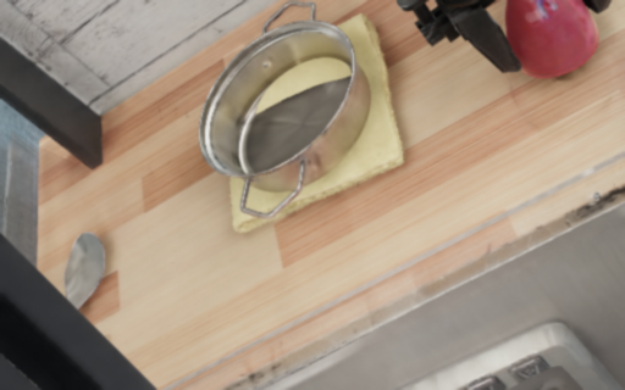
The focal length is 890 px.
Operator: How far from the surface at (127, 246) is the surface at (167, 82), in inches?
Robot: 5.0 inches
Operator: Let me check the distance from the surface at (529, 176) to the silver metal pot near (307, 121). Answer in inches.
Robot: 5.4 inches
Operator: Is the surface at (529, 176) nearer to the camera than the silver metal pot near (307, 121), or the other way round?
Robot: the surface at (529, 176)
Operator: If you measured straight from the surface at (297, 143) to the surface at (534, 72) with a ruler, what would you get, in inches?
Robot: 5.3 inches
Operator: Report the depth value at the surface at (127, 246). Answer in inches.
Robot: 21.2 inches
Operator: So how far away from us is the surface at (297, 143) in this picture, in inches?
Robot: 19.3 inches
